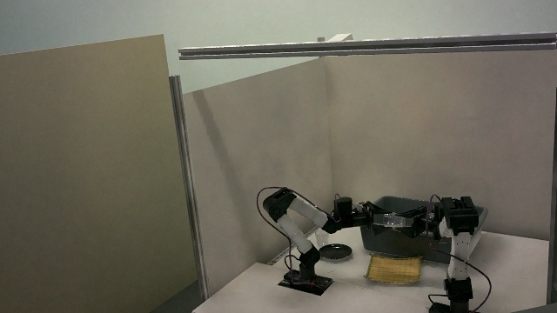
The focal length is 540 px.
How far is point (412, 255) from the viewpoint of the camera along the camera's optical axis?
2347 mm

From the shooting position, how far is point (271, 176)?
8.185ft

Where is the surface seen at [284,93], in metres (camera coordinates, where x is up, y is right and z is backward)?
(0.294, 0.026, -2.528)

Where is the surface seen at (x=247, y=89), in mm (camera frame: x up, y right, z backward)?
(281, -130, -2290)

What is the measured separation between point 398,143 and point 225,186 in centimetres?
97.3

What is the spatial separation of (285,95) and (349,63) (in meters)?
0.425

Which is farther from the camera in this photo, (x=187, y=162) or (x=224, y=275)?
(x=224, y=275)

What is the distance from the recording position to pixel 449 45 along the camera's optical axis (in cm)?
141.5

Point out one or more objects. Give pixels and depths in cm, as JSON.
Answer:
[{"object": "woven square mat", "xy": [385, 274], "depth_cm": 224.0}, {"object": "black plate", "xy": [332, 249], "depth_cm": 250.7}]

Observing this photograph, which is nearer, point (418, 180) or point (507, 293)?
point (507, 293)

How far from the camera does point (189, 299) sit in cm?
369.9

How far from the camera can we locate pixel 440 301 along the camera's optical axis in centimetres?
202.3

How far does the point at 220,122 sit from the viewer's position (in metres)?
2.157

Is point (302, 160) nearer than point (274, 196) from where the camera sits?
No

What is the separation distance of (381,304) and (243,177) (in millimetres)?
763

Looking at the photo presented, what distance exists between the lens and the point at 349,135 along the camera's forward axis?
2.861 meters

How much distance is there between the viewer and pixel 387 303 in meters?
2.026

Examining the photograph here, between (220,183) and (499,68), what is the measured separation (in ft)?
4.249
